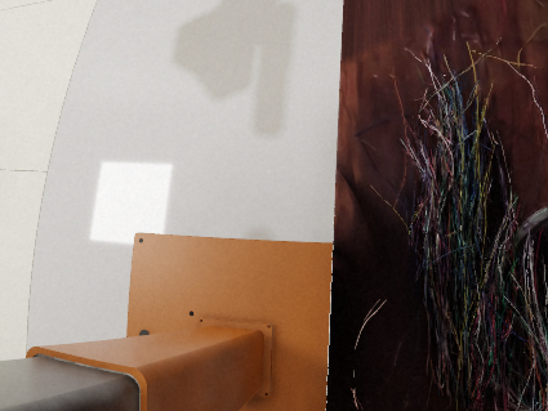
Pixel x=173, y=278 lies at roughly 103.2 centimetres from the camera.
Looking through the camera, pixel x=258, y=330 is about 95.4 centimetres away.
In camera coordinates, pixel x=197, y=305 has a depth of 100.9 centimetres.
